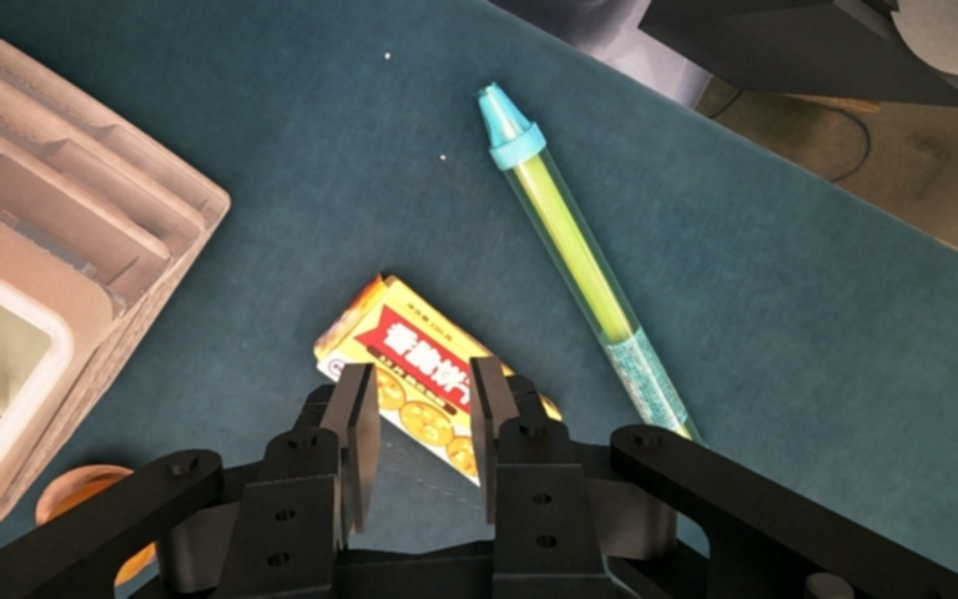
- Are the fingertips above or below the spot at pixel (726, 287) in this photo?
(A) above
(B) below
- (B)
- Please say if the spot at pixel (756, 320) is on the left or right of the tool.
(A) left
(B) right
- (B)
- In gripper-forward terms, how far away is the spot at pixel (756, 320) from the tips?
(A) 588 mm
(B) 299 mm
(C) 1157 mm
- (B)
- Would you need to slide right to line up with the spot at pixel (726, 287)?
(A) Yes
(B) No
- (A)
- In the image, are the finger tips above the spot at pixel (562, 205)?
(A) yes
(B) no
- (B)
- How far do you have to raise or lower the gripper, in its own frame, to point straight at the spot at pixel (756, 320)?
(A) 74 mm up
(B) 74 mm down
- (B)
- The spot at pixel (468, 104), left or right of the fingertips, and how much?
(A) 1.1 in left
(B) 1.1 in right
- (B)
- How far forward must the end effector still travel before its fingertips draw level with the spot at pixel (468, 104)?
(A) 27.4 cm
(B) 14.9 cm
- (A)
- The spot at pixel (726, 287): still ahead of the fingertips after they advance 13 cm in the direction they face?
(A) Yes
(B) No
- (A)
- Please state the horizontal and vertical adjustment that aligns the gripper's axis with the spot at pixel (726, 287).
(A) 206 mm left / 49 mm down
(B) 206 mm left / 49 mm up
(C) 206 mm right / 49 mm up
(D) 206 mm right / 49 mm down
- (D)
